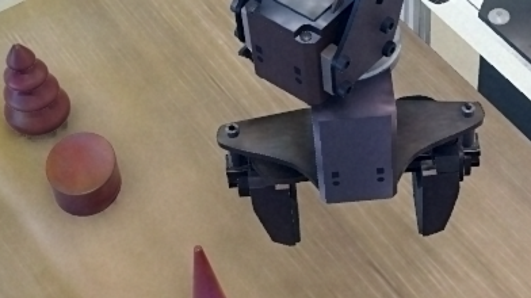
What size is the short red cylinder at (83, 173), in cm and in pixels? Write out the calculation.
True size ≈ 3.4 cm
Opposite edges: (50, 185), (117, 162)
Apparent size = √((117 - 50)² + (185 - 162)²) = 71 px
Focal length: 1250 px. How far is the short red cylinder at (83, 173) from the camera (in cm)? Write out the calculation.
Distance from the camera = focal length · true size / apparent size = 1250 · 3.4 / 71 = 59.9 cm
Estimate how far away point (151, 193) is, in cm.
62.7
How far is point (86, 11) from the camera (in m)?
0.705
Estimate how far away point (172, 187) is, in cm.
62.9
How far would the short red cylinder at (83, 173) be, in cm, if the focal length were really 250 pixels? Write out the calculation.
Distance from the camera = focal length · true size / apparent size = 250 · 3.4 / 71 = 12.0 cm
